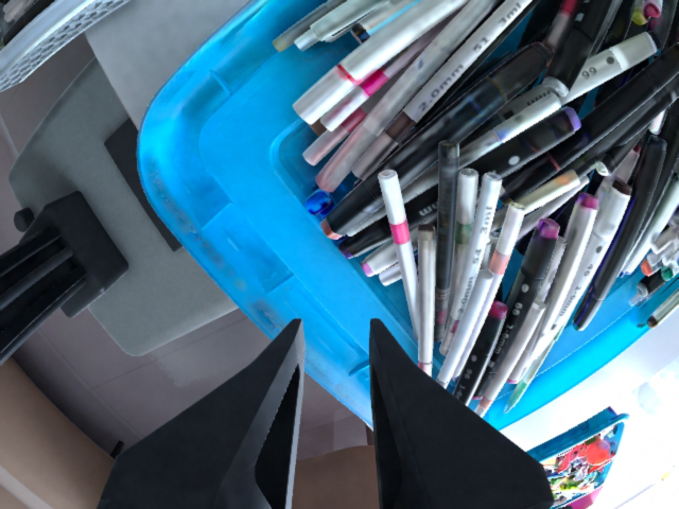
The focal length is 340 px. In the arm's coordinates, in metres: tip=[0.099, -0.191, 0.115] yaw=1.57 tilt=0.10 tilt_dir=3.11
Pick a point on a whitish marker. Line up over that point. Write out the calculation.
Whitish marker: pixel (379, 115)
Where the gripper would land: (339, 233)
Offset right in the picture ≈ 0.020 m
Offset up in the picture ≈ 0.067 m
Picture right, in the arm's axes = (cos(yaw), sin(yaw)) = (cos(1.57), sin(1.57)) = (0.001, 1.000)
Picture up, in the arm's axes = (-sin(yaw), cos(yaw)) = (-1.000, 0.001)
Move = offset right × picture right + offset up × picture up = 0.020 × (0.001, 1.000) + 0.067 × (-1.000, 0.001) = (-0.067, 0.020) m
Target = tip + move = (0.099, -0.191) + (-0.067, 0.020) = (0.032, -0.171) m
Length of the move = √((-0.067)² + 0.020²) = 0.070 m
Lined up already (within 0.02 m)? 0.070 ≥ 0.02, so no
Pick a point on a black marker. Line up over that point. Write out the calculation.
Black marker: pixel (469, 376)
Where the gripper would land: (339, 233)
Offset right in the picture ≈ 0.092 m
Offset up in the picture ≈ -0.103 m
Picture right, in the arm's axes = (cos(yaw), sin(yaw)) = (cos(1.57), sin(1.57)) = (0.001, 1.000)
Picture up, in the arm's axes = (-sin(yaw), cos(yaw)) = (-1.000, 0.001)
Move = offset right × picture right + offset up × picture up = 0.092 × (0.001, 1.000) + (-0.103) × (-1.000, 0.001) = (0.103, 0.092) m
Target = tip + move = (0.099, -0.191) + (0.103, 0.092) = (0.202, -0.099) m
Length of the move = √(0.103² + 0.092²) = 0.138 m
Lined up already (within 0.02 m)? 0.138 ≥ 0.02, so no
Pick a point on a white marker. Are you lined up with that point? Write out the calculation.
White marker: pixel (501, 259)
Where the gripper would land: (339, 233)
Offset right in the picture ≈ 0.087 m
Offset up in the picture ≈ -0.004 m
Picture right, in the arm's axes = (cos(yaw), sin(yaw)) = (cos(1.57), sin(1.57)) = (0.001, 1.000)
Picture up, in the arm's axes = (-sin(yaw), cos(yaw)) = (-1.000, 0.001)
Move = offset right × picture right + offset up × picture up = 0.087 × (0.001, 1.000) + (-0.004) × (-1.000, 0.001) = (0.004, 0.087) m
Target = tip + move = (0.099, -0.191) + (0.004, 0.087) = (0.103, -0.104) m
Length of the move = √(0.004² + 0.087²) = 0.087 m
Lined up (within 0.02 m)? 0.087 ≥ 0.02, so no
